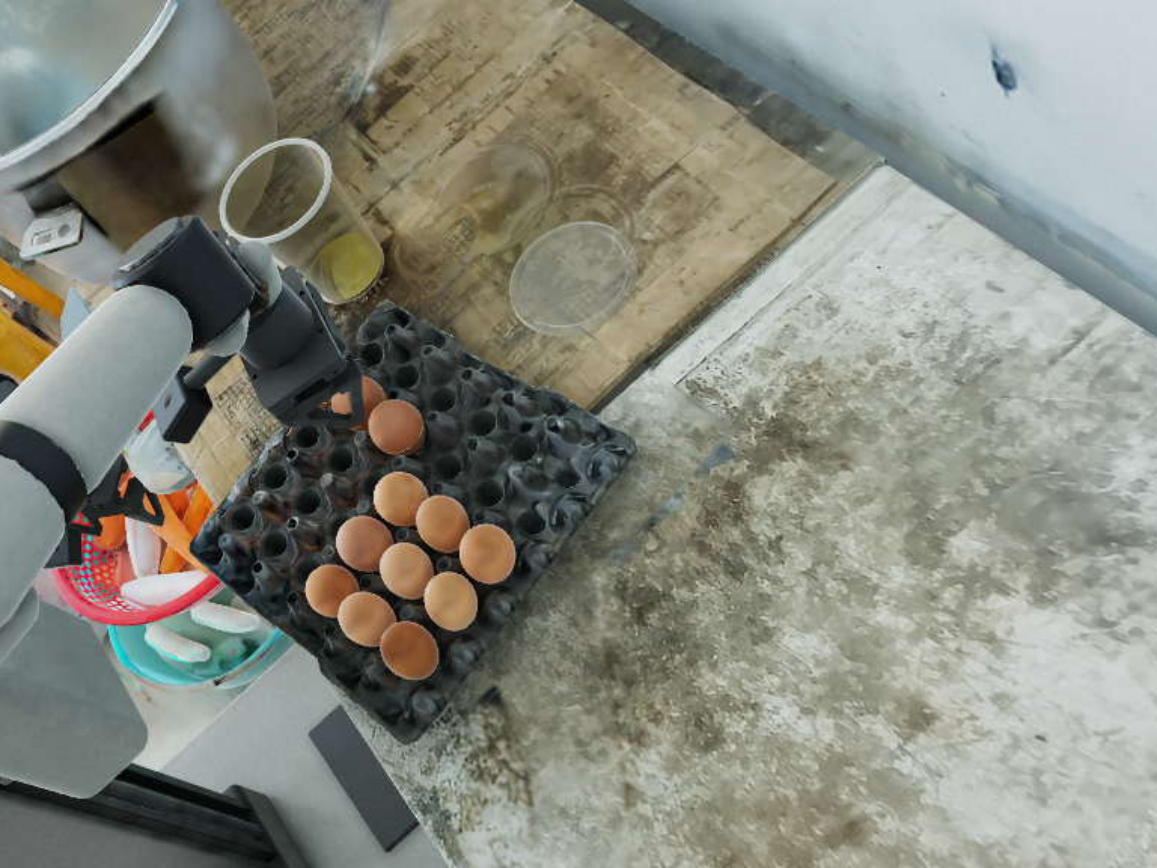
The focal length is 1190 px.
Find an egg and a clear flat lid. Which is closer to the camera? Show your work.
Egg: at (437, 516), depth ≈ 86.6 cm
Clear flat lid: at (570, 262), depth ≈ 102.0 cm
Compare the depths: 86.6 < 102.0
Closer: egg
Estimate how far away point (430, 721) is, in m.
0.85
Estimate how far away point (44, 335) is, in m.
2.40
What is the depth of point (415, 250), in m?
1.10
